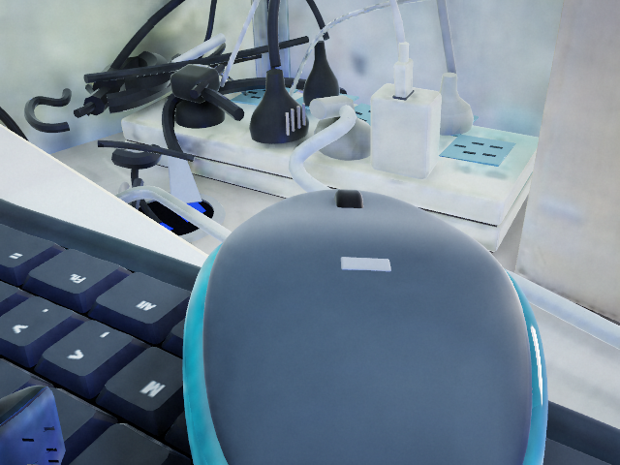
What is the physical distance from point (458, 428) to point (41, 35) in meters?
0.42

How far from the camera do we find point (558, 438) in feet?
0.41

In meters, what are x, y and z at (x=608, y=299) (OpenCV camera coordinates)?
(0.130, 0.029, 0.272)

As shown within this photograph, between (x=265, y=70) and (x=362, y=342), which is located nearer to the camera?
(x=362, y=342)

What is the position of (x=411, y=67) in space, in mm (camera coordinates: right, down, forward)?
(51, -83, 313)

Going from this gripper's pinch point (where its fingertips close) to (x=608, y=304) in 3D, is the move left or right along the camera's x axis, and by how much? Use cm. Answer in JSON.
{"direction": "right", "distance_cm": 11.9}

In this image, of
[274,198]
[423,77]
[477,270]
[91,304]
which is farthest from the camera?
[423,77]

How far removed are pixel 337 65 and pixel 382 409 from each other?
45.9 centimetres

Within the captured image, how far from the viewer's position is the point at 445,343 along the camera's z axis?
87 millimetres

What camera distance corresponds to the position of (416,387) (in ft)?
0.27

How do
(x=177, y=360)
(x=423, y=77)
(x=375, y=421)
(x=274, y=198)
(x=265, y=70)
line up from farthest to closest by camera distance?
(x=265, y=70) > (x=423, y=77) > (x=274, y=198) > (x=177, y=360) > (x=375, y=421)

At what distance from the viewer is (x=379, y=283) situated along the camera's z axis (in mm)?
94

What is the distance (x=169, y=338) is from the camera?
0.467ft

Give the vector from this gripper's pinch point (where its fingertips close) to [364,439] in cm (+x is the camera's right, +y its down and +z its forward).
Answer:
(-0.5, 0.1, 0.2)

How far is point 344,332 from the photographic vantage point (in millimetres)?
87

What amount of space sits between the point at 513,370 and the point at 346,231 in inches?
1.47

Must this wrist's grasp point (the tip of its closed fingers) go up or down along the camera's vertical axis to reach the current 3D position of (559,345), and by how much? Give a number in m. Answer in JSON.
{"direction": "down", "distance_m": 0.023}

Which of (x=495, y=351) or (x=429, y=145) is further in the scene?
(x=429, y=145)

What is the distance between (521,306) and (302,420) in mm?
41

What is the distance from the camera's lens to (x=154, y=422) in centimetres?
12.2

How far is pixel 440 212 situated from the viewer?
13.03 inches

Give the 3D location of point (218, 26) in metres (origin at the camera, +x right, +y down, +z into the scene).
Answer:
(-0.075, -0.169, 0.511)

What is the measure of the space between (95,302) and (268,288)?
0.07 metres

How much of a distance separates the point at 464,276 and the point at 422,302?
11 millimetres

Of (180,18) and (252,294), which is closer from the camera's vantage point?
(252,294)

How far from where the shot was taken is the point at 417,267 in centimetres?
9.8

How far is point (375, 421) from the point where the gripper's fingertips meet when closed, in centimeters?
0.5
